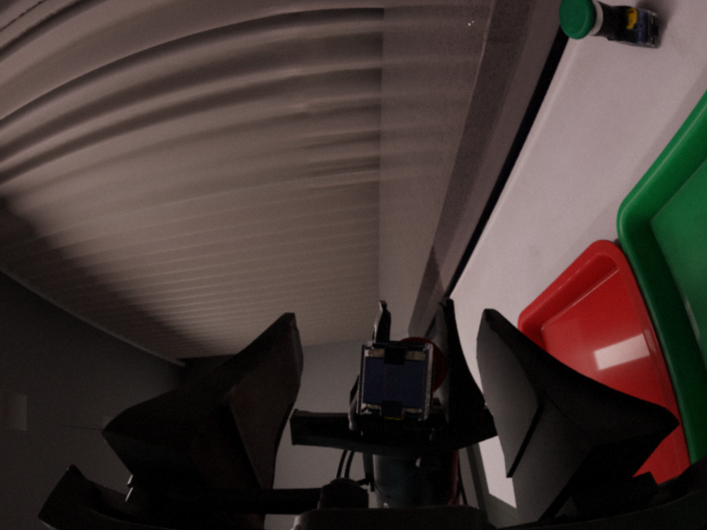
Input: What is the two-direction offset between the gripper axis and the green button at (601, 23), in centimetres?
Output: 14.6 centimetres right, then 14.5 centimetres up
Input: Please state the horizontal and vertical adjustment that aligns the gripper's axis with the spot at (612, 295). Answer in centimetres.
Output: 21.7 centimetres right, then 8.5 centimetres down
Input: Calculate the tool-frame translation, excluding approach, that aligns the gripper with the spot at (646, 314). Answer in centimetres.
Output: 19.4 centimetres right, then 5.8 centimetres down
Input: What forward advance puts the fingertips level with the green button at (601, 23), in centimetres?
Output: 12.2 centimetres
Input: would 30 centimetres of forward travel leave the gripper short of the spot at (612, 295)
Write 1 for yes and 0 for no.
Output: 0
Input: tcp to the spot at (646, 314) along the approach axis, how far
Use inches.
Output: 3.1 inches
